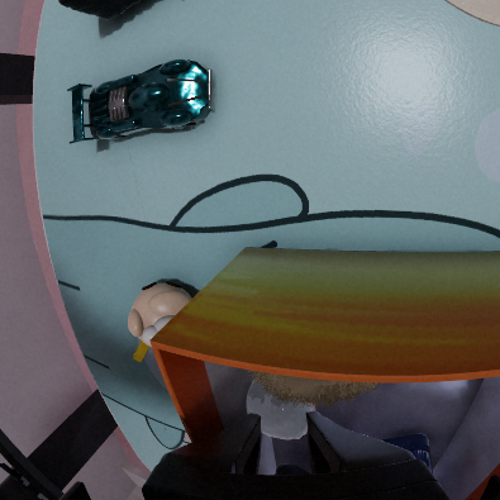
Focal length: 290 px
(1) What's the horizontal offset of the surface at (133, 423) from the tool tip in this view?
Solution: Maybe 148 mm left.
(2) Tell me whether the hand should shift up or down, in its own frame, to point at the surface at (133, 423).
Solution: Move the gripper down.
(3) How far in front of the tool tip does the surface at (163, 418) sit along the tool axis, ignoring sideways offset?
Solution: Close to 79 mm.
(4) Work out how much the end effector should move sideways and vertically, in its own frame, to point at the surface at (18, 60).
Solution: Move 267 mm left and 264 mm up.
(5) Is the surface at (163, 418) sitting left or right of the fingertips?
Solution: The answer is left.
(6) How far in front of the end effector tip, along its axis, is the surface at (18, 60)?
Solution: About 34 mm along the axis.
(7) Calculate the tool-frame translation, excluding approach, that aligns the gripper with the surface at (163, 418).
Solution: Move 99 mm left and 61 mm down.
